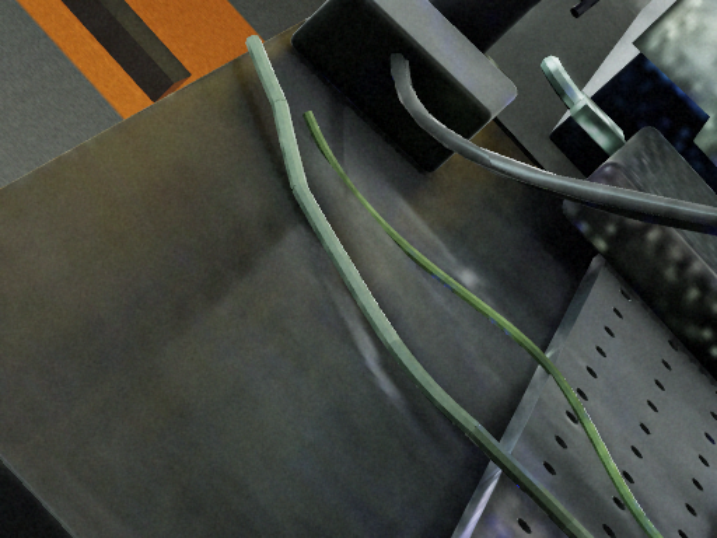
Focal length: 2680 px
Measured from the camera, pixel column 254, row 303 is 73.3 cm away.
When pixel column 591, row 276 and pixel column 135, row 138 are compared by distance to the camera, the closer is pixel column 135, row 138.
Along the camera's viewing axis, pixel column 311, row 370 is 73.0 cm out.
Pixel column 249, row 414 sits 67.8 cm from the camera.
